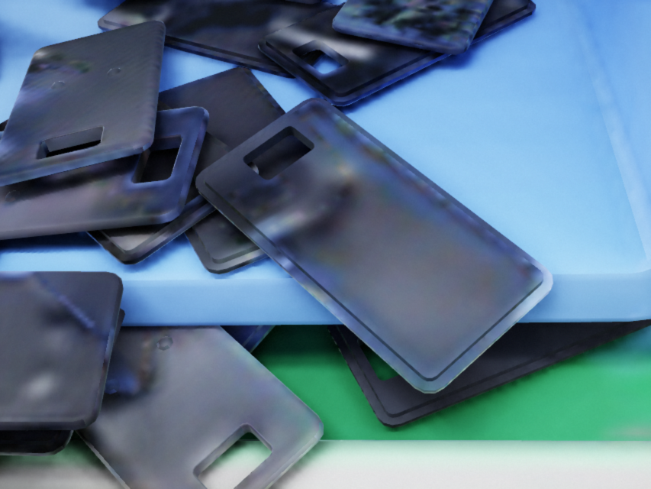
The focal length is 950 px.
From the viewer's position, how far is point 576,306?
18.3 cm

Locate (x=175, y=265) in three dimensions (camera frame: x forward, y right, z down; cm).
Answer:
(19.1, -3.0, 0.4)

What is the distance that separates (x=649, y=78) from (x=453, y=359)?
0.216 ft

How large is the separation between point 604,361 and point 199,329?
8.6 cm

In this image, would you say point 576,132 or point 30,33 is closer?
point 576,132

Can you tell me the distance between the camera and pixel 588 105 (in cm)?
21.7

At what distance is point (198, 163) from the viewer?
0.202m

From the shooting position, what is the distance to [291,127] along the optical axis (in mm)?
200

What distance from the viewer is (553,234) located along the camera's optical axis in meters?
0.186

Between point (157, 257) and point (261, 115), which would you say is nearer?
point (157, 257)

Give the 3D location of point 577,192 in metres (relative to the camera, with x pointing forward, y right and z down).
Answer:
(0.195, 0.052, -0.011)

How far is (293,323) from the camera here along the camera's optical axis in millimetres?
193

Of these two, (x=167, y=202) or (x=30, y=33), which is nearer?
(x=167, y=202)

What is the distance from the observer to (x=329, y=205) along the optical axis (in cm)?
18.7

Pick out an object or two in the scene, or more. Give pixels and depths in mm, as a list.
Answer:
- cover (355,257): 179 mm

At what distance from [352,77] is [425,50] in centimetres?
2.1

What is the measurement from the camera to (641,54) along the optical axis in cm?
18.4
